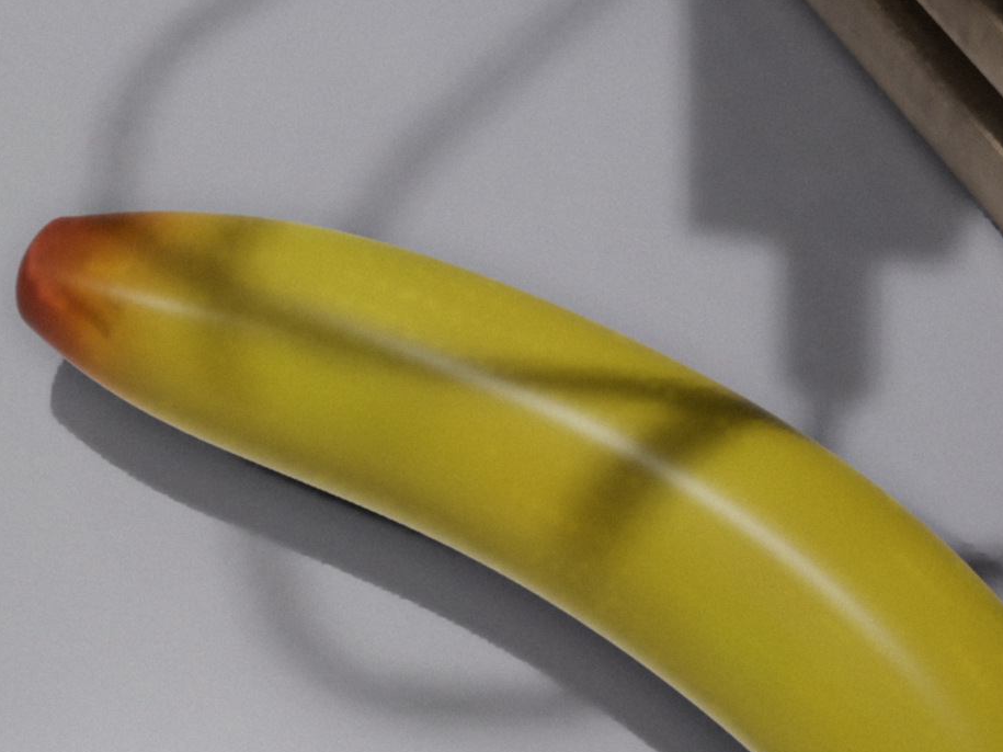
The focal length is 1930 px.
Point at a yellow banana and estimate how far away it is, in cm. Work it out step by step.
Location: (809, 596)
Opposite edges: (538, 595), (677, 360)
Apparent size = √((677 - 538)² + (595 - 360)²) = 273 px
Real size ≈ 3.4 cm
Depth = focal length · real size / apparent size = 1930 · 3.4 / 273 = 24.0 cm
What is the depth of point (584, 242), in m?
0.298
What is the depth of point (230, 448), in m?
0.254
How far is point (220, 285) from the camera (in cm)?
24.6
